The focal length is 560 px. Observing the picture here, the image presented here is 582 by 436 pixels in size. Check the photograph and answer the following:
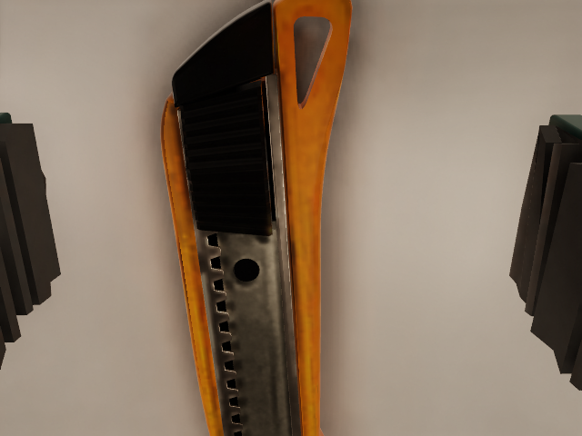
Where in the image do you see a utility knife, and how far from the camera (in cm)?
(244, 258), 11.8 cm

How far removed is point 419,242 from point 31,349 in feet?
0.332

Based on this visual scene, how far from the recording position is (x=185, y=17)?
0.362 ft

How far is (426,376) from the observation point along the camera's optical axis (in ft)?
0.489

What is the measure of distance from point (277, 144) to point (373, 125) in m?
0.025

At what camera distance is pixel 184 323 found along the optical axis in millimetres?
141

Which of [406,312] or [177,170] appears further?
[406,312]

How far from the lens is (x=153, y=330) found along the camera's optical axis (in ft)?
0.465

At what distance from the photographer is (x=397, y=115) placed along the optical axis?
11.9cm

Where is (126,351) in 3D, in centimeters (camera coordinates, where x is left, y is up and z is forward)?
(4.2, -3.4, 14.4)

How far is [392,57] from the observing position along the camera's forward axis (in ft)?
0.375

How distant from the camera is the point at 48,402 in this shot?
5.95 inches

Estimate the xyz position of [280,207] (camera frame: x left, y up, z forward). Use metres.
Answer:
(0.002, 0.002, 0.112)

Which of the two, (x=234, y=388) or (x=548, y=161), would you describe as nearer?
(x=548, y=161)

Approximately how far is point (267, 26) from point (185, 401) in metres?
0.102

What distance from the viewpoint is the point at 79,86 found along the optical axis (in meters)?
0.116

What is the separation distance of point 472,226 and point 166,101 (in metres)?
0.074

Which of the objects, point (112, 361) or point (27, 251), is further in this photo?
point (112, 361)
